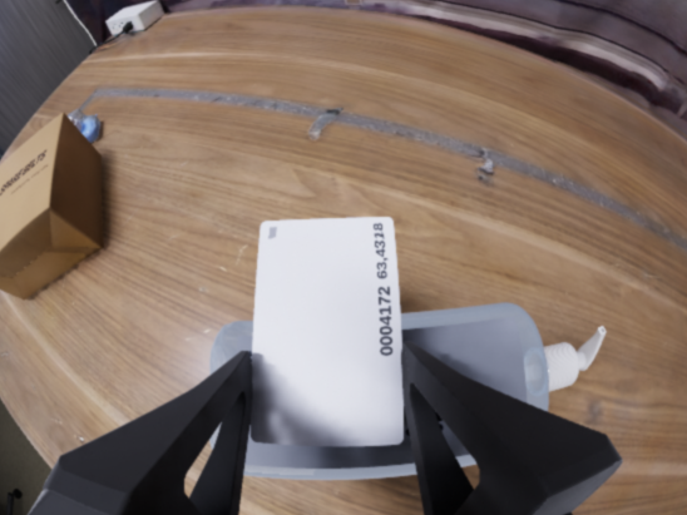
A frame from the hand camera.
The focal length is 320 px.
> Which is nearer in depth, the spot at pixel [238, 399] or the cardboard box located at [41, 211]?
The spot at pixel [238, 399].
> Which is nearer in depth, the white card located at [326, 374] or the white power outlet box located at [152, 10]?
The white card.
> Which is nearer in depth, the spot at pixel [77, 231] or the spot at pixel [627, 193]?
The spot at pixel [77, 231].
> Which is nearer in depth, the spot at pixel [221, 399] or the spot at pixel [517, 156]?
The spot at pixel [221, 399].
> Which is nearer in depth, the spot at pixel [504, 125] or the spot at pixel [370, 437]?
The spot at pixel [370, 437].
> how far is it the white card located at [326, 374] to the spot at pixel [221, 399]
43 mm.
